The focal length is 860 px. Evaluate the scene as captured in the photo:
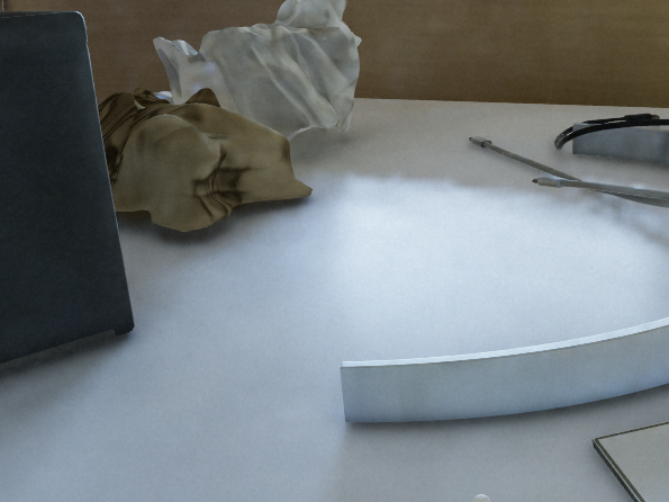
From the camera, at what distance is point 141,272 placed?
458 mm

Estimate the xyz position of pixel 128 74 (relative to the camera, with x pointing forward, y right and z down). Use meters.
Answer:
(1.276, -0.291, -0.250)

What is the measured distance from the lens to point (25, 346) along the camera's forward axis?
1.169ft

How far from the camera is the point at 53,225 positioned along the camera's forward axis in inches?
13.76

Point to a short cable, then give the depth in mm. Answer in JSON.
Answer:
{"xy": [647, 193], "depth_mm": 456}

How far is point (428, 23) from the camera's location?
0.978 m

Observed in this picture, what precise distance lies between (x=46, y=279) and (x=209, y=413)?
0.097 metres

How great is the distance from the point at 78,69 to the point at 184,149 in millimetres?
163

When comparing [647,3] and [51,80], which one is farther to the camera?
[647,3]

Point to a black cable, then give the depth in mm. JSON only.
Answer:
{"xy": [645, 117], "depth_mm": 691}

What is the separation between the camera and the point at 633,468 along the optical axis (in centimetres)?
23.9

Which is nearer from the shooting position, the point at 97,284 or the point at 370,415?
the point at 370,415

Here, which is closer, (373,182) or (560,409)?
(560,409)

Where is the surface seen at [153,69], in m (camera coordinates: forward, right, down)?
(1.245, -0.250, -0.253)

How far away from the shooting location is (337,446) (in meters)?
0.275

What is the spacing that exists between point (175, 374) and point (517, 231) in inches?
8.48

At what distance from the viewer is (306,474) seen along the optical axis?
26.1 cm

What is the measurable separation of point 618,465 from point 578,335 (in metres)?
0.097

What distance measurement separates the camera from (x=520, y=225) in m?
0.477
